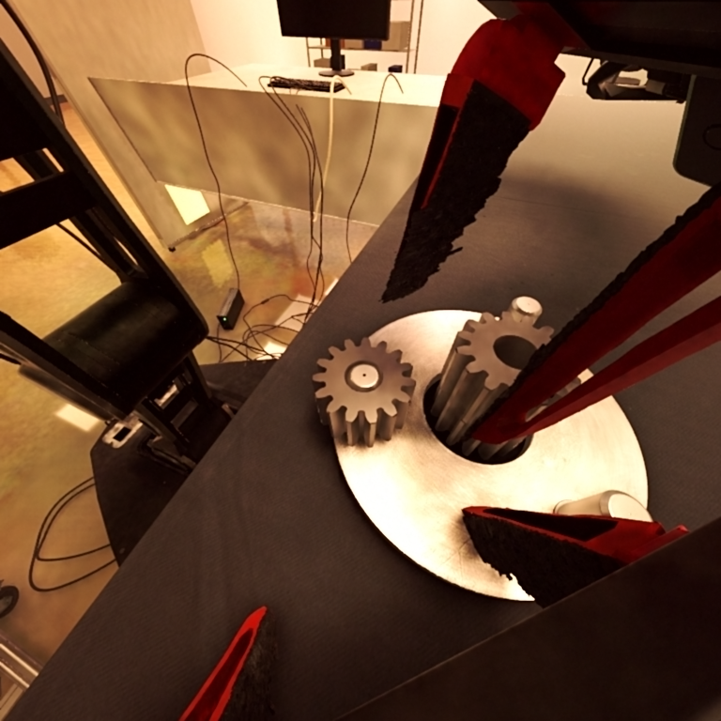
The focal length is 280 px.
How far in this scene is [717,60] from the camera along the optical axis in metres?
0.050

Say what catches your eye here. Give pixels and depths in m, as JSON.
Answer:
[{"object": "charger", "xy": [232, 303], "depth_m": 1.385}, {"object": "metal gear", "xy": [353, 417], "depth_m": 0.102}]

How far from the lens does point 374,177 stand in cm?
109.3

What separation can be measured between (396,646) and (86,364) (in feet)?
1.308

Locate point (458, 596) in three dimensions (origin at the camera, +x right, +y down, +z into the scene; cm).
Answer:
(3.4, 8.2, 9.7)

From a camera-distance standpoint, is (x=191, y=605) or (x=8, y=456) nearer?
(x=191, y=605)

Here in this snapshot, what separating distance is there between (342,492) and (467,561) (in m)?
0.051

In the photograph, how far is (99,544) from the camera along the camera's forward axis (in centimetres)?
85.5

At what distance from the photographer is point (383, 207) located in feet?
3.817

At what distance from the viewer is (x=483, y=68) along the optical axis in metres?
0.065

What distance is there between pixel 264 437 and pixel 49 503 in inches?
52.85

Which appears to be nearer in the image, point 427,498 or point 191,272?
point 427,498

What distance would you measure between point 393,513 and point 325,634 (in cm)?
4.2

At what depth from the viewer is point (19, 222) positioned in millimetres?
239

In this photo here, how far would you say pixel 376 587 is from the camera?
0.322 ft

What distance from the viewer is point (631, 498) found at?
8.5 cm

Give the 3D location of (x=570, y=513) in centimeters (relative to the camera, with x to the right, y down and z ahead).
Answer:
(7.4, 5.4, 9.7)

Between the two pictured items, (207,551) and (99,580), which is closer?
(207,551)
